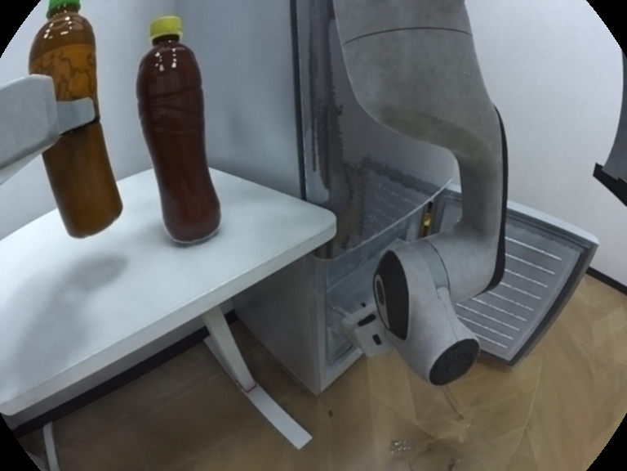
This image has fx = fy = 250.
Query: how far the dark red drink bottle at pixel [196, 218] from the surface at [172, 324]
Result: 0.10 m
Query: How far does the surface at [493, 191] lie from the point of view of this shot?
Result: 0.20 m
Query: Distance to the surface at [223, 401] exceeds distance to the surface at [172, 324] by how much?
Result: 0.55 m
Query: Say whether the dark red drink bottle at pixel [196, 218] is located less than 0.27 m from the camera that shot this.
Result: yep
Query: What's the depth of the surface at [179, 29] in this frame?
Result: 0.14 m
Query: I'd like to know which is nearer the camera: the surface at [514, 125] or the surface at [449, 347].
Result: the surface at [449, 347]
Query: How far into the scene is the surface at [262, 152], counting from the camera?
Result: 0.38 m
